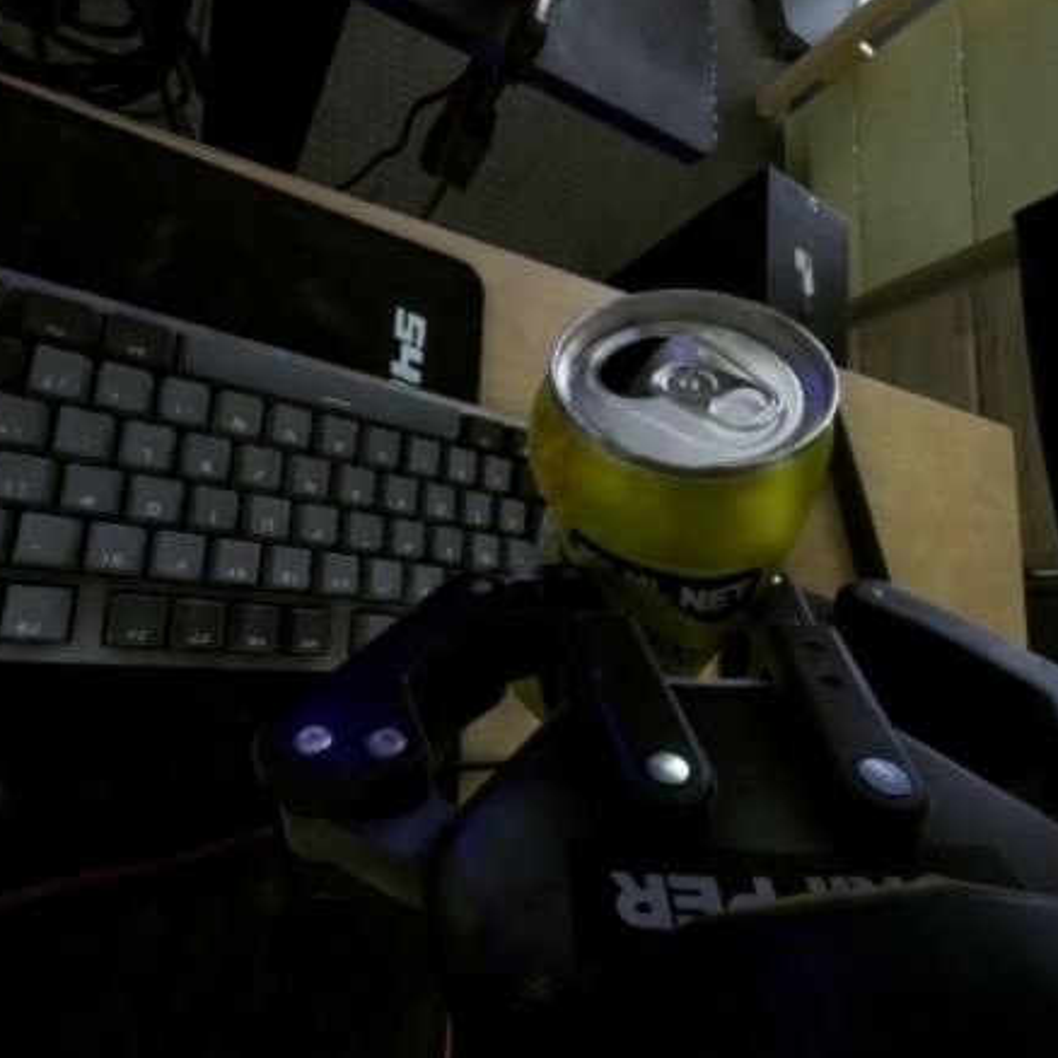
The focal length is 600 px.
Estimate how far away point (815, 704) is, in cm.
8.4
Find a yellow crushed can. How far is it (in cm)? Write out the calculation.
Position in the image: (706, 419)
Edges: (529, 423), (805, 523)
Span in pixels = sqrt((805 - 529)**2 + (523 - 423)**2) = 294 px
Actual span ~ 5.6 cm
Distance = focal length * actual span / span in pixels = 600 * 5.6 / 294 = 11.4 cm
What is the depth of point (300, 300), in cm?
27.4
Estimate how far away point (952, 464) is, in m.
0.596
